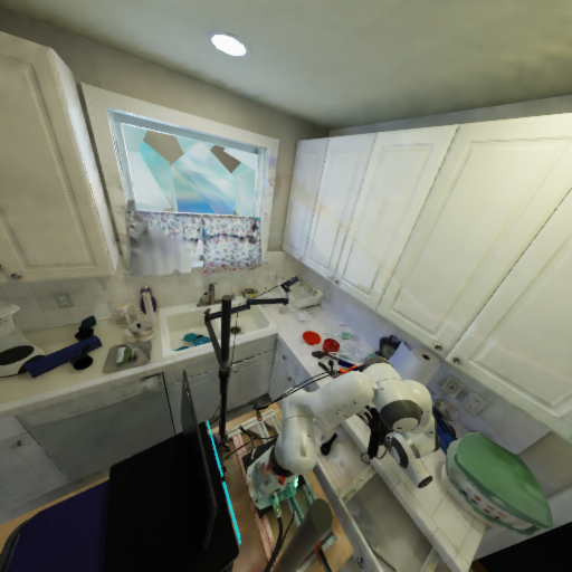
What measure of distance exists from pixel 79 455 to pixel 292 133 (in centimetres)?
260.5

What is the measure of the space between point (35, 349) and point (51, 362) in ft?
0.492

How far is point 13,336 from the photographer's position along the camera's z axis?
1094 mm

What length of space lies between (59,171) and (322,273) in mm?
1493

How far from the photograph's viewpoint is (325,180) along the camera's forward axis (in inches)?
55.06

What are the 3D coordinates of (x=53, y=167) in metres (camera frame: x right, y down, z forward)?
(-0.985, -0.503, 0.840)

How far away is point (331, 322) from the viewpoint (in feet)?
6.095

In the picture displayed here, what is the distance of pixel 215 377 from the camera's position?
1.517 meters

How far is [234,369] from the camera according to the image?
155.4cm

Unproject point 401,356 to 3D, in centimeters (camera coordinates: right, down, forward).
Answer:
(75.8, 46.5, 130.1)

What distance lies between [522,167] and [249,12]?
1.004m

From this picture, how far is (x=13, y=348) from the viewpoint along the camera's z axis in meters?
1.093

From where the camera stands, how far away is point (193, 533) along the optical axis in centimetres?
54.1

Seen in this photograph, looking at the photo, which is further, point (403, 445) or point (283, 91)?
point (283, 91)

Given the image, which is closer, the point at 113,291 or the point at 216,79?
the point at 216,79

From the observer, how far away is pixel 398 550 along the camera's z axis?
2.707ft

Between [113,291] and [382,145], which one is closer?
[382,145]
